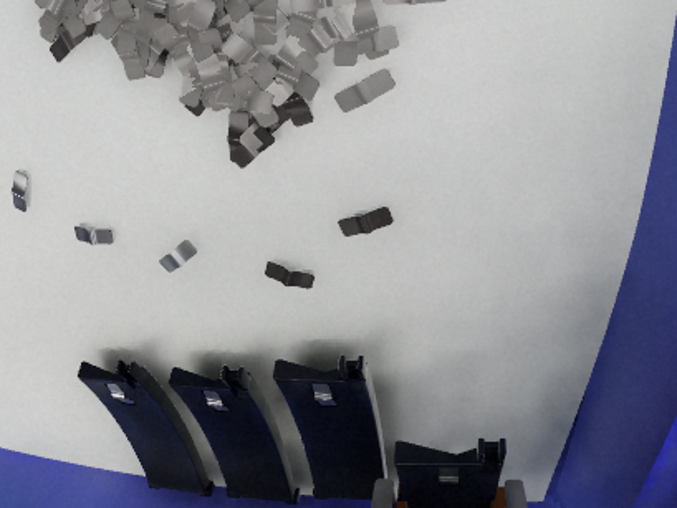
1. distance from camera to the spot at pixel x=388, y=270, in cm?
10.5 centimetres from the camera.
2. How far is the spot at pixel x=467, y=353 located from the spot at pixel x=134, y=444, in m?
0.098 metres or so.
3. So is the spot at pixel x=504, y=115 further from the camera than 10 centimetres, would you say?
nope
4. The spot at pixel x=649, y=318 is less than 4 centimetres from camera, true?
nope
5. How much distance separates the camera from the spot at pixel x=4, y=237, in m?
I'd estimate 0.118 metres.
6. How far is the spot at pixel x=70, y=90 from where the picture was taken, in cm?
It's roughly 9.4 centimetres from the lens.
